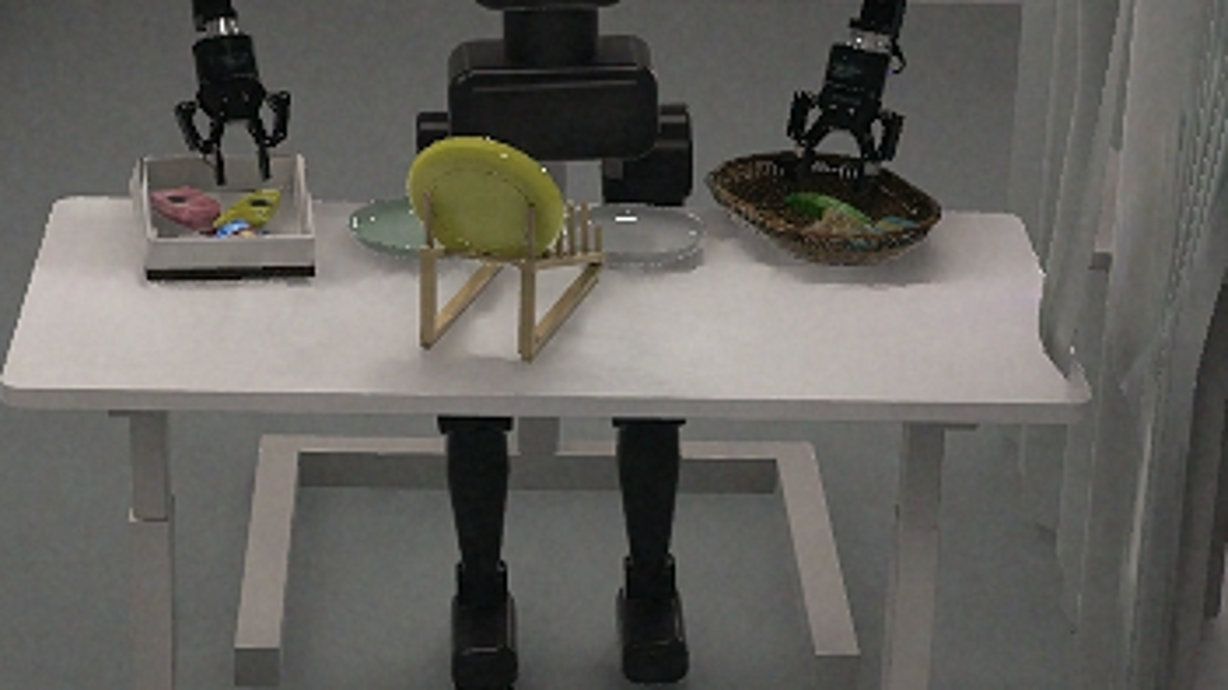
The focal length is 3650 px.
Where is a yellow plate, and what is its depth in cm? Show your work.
Position in the image: (477, 204)
Edges: (409, 185), (563, 207)
Size in the image = sqrt((563 - 409)^2 + (207 - 185)^2) = 156 px
Physical size: about 17.4 cm
Depth = focal length * physical size / size in the image = 3650 * 17.4 / 156 = 407.1 cm
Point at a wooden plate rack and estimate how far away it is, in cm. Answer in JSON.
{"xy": [565, 306], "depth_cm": 418.6}
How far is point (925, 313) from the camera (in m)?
4.248
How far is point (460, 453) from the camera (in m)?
4.839
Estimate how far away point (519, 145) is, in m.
4.649
